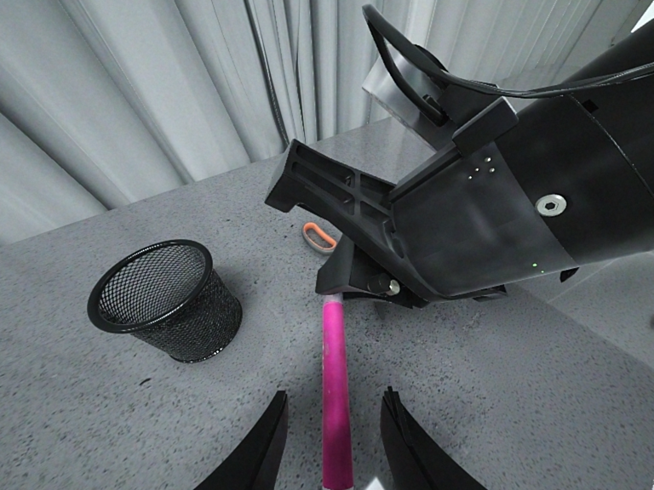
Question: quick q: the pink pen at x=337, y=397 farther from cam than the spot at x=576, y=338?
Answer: nope

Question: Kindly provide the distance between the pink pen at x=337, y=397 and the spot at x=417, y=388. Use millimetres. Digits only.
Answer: 125

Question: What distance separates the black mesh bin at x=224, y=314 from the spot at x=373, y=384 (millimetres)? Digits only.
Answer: 160

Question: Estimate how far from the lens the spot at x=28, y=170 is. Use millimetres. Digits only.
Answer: 309

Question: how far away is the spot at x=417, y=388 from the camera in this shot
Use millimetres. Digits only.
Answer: 201

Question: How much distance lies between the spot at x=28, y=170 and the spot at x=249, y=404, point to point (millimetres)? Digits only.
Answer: 456

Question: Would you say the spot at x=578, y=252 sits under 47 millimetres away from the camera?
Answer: nope

